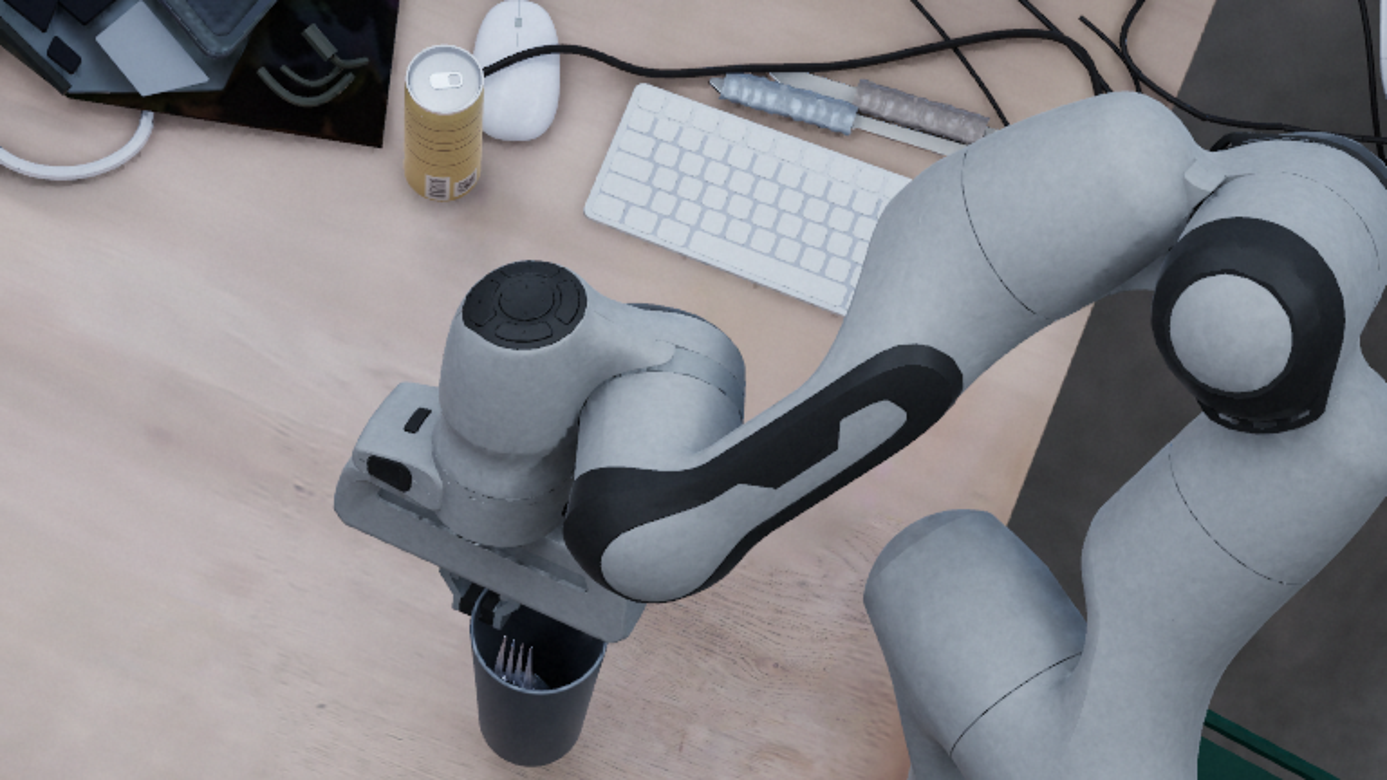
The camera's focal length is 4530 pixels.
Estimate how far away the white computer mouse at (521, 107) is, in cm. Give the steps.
Physical span ≈ 5.6 cm
Opposite edges: (521, 61), (521, 140)
Apparent span = 140 - 61 = 79 px
Depth = focal length × physical span / apparent span = 4530 × 5.6 / 79 = 321.1 cm
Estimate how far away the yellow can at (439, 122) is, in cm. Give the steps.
Physical span ≈ 5.3 cm
Opposite edges: (404, 122), (482, 124)
Apparent span = √((482 - 404)² + (124 - 122)²) = 78 px
Depth = focal length × physical span / apparent span = 4530 × 5.3 / 78 = 307.8 cm
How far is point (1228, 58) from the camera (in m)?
4.083
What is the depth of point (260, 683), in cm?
298.5
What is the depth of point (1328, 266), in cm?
239.7
